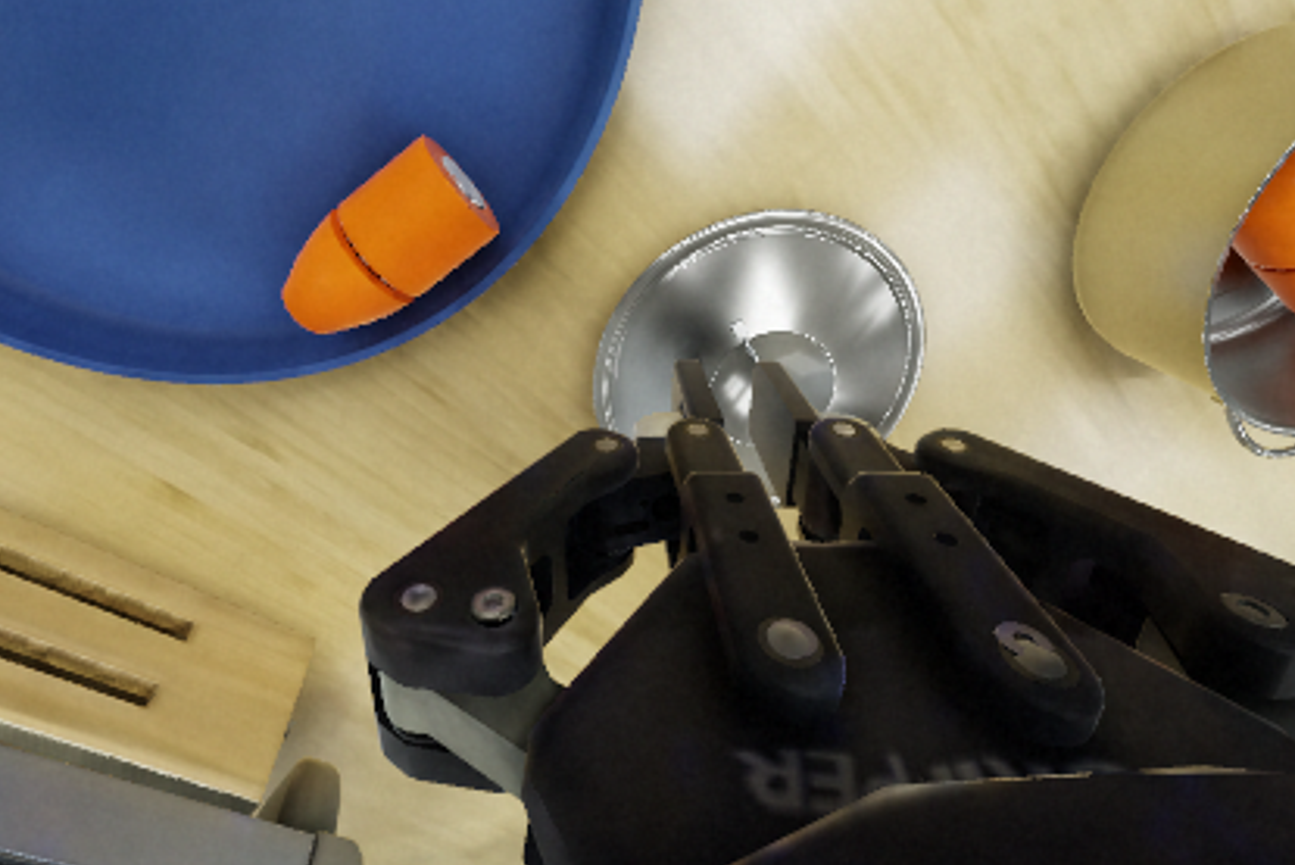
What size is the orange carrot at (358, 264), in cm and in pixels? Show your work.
Physical span ~ 6.2 cm
Endpoints: (293, 318), (467, 178)
Span in pixels = sqrt((467 - 293)**2 + (318 - 178)**2) = 223 px
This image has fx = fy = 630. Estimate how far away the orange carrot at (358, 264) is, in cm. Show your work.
Depth = focal length * physical span / span in pixels = 630 * 6.2 / 223 = 17.5 cm
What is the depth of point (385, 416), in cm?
22.3
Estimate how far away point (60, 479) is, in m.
0.221
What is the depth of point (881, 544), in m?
0.091
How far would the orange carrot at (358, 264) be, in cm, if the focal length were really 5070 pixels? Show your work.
Depth = focal length * physical span / span in pixels = 5070 * 6.2 / 223 = 141.0 cm
